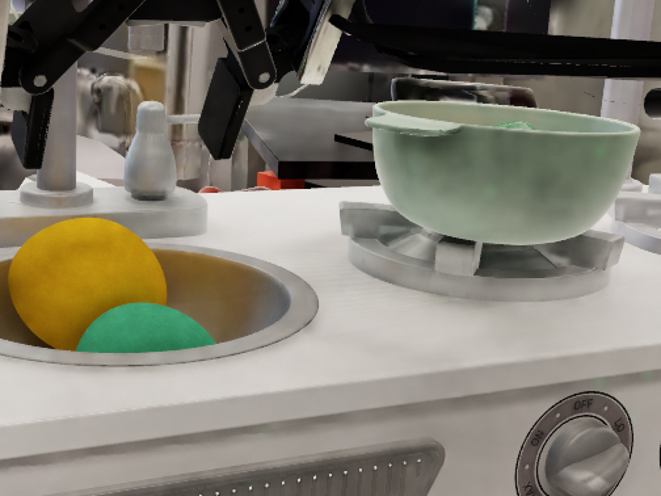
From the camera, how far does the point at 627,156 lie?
46.4 cm

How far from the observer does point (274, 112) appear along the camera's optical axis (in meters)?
2.019

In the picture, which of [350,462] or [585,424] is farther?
[585,424]

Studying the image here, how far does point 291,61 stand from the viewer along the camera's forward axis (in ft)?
1.379

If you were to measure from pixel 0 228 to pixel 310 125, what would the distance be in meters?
1.387

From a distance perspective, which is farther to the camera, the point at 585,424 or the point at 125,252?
the point at 125,252

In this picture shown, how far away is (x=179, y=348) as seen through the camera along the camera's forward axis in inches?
16.94

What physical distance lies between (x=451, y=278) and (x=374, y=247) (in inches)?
1.95

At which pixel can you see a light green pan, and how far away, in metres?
(445,171), 0.447 metres

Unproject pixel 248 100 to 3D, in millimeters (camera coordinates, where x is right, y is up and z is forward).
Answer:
(-32, 57, 423)

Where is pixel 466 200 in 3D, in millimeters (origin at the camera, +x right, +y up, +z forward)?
(56, 20, 448)

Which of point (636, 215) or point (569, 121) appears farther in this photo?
point (636, 215)

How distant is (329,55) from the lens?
41.6 centimetres

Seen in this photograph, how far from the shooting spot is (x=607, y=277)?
0.518 metres

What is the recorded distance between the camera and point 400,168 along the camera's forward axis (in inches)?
18.25

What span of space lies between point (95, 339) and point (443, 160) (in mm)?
158

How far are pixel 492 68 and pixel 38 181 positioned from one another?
0.878 ft

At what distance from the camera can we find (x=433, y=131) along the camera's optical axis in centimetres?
43.0
